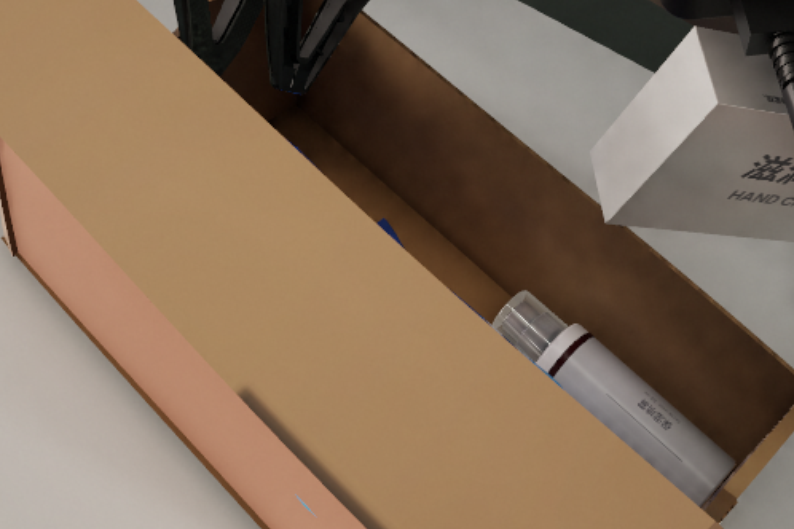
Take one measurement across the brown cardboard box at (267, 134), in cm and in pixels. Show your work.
Actual size ≈ 17.6 cm
Edges: (89, 339), (370, 17)
Size in the image = √((370 − 89)² + (339 − 17)²) = 427 px
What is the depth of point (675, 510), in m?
0.19
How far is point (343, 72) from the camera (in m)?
0.52
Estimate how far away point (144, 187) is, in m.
0.22
